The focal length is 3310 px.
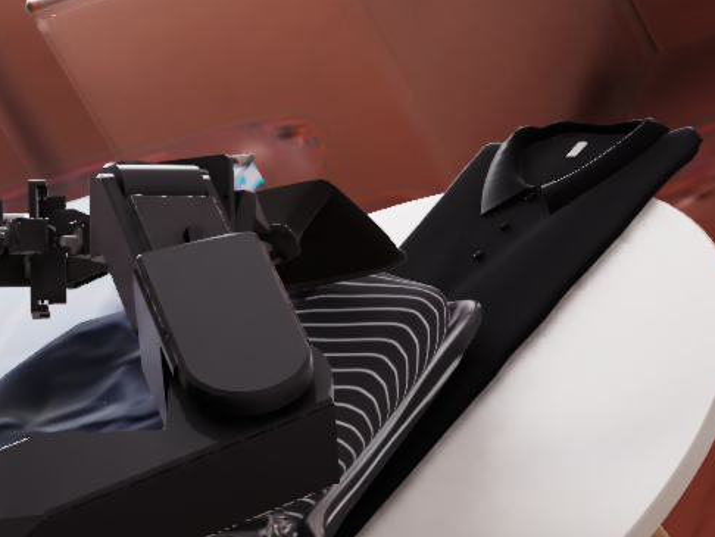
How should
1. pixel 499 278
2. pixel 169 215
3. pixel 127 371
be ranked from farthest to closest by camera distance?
pixel 127 371
pixel 499 278
pixel 169 215

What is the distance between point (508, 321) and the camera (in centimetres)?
262.5

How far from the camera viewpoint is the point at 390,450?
2519mm

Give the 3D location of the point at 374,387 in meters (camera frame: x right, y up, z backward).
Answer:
(0.013, -0.090, -2.504)

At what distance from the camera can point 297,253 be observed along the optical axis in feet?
8.017

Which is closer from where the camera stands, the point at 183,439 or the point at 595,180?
the point at 183,439

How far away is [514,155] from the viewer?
2.856 meters

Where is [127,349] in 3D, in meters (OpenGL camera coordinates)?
(-0.203, -0.071, -2.907)

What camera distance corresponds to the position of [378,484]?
2.509m

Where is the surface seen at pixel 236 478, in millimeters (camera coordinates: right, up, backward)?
(-73, -126, -1986)

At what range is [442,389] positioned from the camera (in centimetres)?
258.6

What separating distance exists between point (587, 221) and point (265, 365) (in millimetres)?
757

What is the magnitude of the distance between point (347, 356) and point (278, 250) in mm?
139

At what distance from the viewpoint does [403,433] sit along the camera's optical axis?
8.301 ft

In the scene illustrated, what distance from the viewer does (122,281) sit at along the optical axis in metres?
2.169

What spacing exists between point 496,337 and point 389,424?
0.447 ft

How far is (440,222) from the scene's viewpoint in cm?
283.0

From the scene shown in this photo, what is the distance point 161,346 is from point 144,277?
5.7 cm

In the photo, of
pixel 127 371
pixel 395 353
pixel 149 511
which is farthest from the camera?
pixel 127 371

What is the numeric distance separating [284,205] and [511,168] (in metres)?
0.395

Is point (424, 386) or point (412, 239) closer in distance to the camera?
point (424, 386)

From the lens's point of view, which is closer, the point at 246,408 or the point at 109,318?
the point at 246,408

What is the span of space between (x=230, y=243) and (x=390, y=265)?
0.455 m
